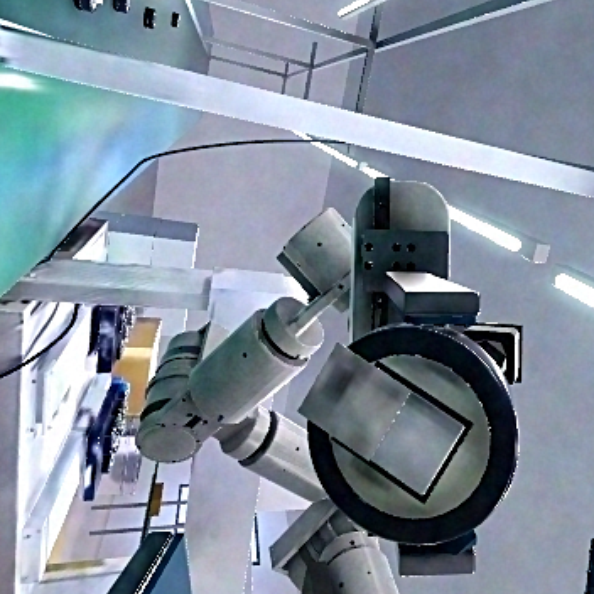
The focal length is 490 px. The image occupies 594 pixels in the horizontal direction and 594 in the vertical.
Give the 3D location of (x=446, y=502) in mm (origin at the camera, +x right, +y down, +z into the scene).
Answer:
(39, 49, 120)

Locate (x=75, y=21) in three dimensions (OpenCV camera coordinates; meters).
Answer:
(-0.333, -0.452, 0.851)

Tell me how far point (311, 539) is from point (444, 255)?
644mm

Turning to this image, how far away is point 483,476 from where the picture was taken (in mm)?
115

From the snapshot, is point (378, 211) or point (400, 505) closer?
point (400, 505)

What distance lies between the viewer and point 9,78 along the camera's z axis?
2.099ft

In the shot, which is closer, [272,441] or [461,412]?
[461,412]

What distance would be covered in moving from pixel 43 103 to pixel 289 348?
0.555 metres

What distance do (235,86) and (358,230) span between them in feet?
1.377

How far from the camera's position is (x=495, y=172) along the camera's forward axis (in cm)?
64.5

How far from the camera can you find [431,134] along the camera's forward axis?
2.018ft

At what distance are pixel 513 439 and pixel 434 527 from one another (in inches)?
1.15

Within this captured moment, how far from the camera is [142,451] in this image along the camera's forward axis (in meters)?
0.572

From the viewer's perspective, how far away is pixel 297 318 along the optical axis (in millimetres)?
451

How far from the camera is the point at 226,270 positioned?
957 mm

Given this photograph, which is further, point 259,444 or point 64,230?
point 64,230

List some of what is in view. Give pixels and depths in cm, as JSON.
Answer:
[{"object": "grey metal post", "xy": [53, 53], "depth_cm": 54.8}]

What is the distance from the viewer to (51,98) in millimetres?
794
